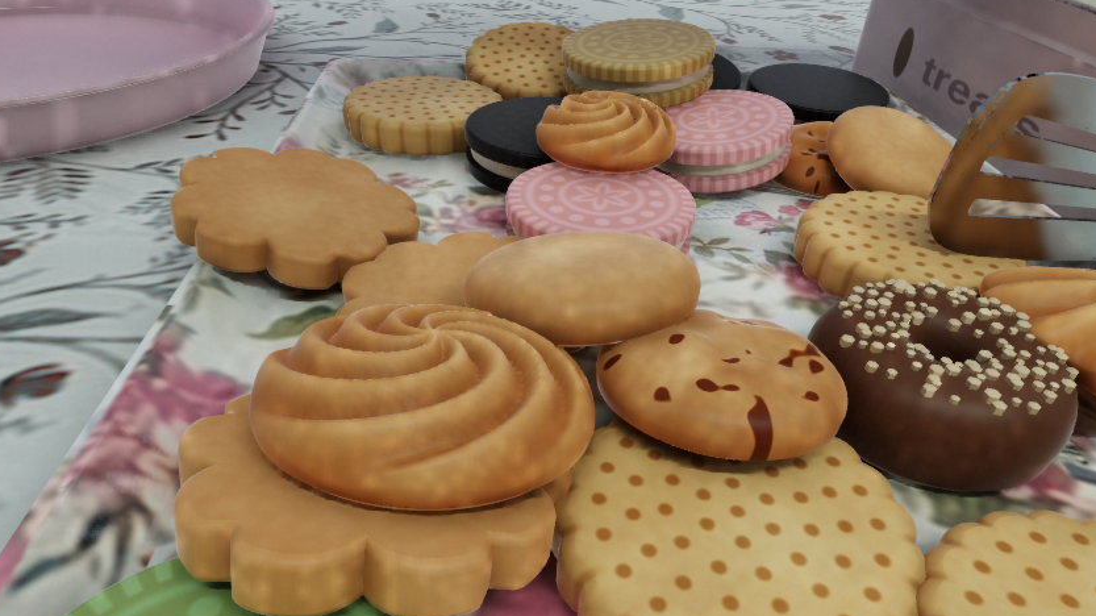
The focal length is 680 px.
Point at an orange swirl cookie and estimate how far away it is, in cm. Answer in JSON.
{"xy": [338, 406], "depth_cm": 8.1}
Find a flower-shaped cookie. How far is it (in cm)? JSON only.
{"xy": [255, 190], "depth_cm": 15.1}
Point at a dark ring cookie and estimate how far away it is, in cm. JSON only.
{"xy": [1012, 396], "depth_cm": 10.7}
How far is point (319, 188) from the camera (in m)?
0.160
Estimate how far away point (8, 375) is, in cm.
12.9
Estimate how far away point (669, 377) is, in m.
0.100
